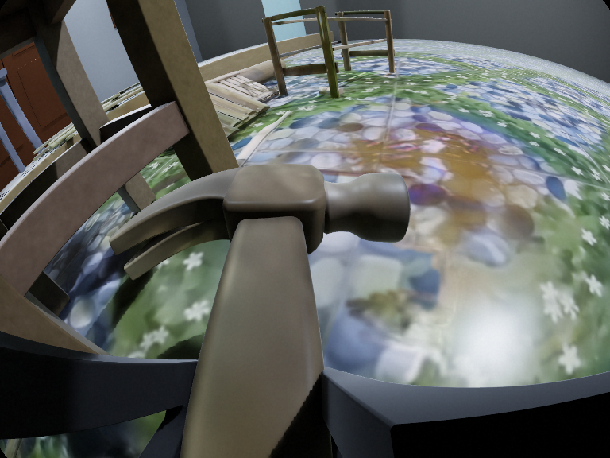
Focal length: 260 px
TCP correction for the thin pale strip located at (251, 145) (mm):
left by 76 / up by 202
fingertip plane to the thin pale strip located at (251, 145) (mm):
328
